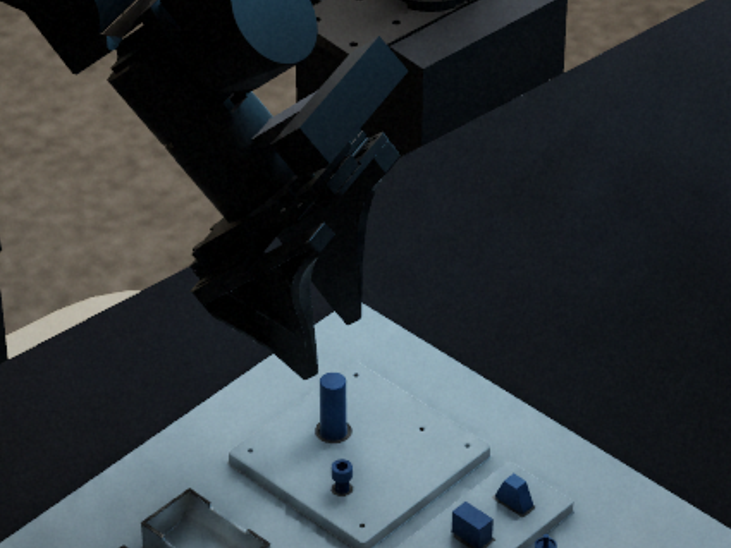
Looking at this photo, what's the depth of pixel (442, 428)?
a: 5.7 ft
b: 8.1 ft
-> a
Depth reading at the blue rectangular block at (479, 531)?
a: 5.4 ft
b: 3.8 ft
-> a
How far does the blue peg at (332, 382) lie from the point of view of this shot?
a: 10.1 ft
b: 5.6 ft
-> b
Find the depth of pixel (575, 363).
a: 3.8 ft
b: 9.1 ft
c: 5.9 ft
-> c
What is the distance between the camera and pixel (706, 26)?
a: 1.5 ft
b: 6.8 ft
c: 0.7 ft
d: 3.2 ft
-> b
dist the blue peg at (332, 382) to pixel (575, 363)? I need it in feet.
-> 0.6 ft
At what distance from the camera does pixel (630, 182) appear?
a: 1.7 ft
b: 6.3 ft
c: 3.3 ft
d: 12.0 ft
-> b
